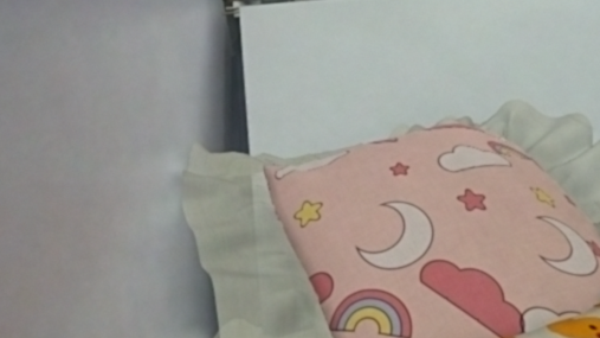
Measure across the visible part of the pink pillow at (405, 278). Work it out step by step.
True size ≈ 14.1 cm
Edge pixels: (219, 325), (596, 230)
Apparent size = √((596 − 219)² + (325 − 230)²) = 389 px
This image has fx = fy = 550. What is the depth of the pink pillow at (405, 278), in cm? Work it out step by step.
Distance from the camera = focal length × true size ÷ apparent size = 550 × 14.1 ÷ 389 = 19.9 cm
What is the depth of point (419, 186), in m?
0.20
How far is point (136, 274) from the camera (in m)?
0.14
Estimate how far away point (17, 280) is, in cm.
8.4
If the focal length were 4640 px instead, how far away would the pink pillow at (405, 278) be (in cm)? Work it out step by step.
Distance from the camera = focal length × true size ÷ apparent size = 4640 × 14.1 ÷ 389 = 168.2 cm
